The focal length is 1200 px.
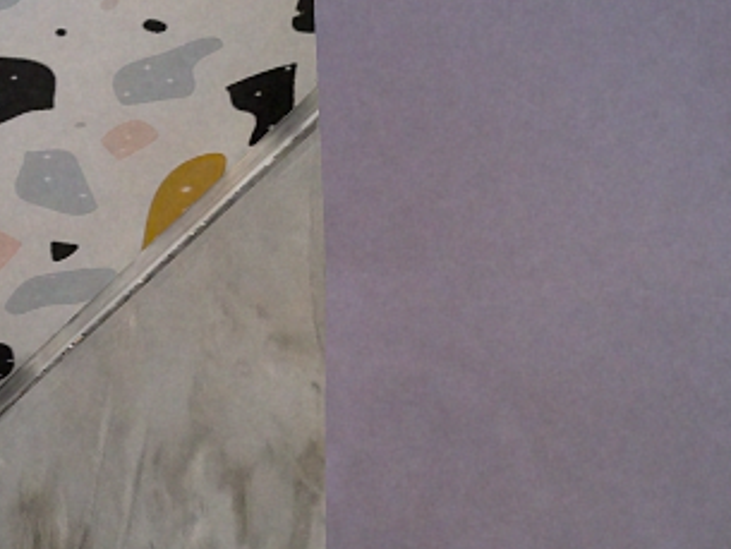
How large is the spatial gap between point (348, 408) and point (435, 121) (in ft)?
0.11

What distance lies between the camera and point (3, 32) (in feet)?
1.25

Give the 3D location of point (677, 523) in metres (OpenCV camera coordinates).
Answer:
(0.031, 0.025, 0.119)

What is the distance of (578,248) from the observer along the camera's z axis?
0.12m

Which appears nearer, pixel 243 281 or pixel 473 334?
pixel 473 334

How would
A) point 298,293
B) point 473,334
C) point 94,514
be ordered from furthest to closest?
1. point 94,514
2. point 298,293
3. point 473,334

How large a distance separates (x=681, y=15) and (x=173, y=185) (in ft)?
1.11

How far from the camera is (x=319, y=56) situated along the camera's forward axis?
12.5cm

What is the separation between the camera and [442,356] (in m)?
0.12

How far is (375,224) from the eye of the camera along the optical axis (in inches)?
4.67

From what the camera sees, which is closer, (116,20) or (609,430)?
(609,430)

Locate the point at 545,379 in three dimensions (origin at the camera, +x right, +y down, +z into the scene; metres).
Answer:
(0.018, 0.011, 0.119)

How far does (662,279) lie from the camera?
12.7 centimetres

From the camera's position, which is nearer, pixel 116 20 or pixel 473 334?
pixel 473 334

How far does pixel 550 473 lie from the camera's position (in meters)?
0.12

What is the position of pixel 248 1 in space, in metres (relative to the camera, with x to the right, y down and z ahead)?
(-0.038, -0.089, 0.398)

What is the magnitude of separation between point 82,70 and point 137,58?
0.061ft

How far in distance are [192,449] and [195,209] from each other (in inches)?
3.84

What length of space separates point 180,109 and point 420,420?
332 millimetres

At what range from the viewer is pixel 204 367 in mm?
411

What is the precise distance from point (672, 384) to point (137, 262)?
0.37m

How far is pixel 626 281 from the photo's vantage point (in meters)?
0.12

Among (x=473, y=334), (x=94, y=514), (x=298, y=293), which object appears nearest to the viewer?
(x=473, y=334)
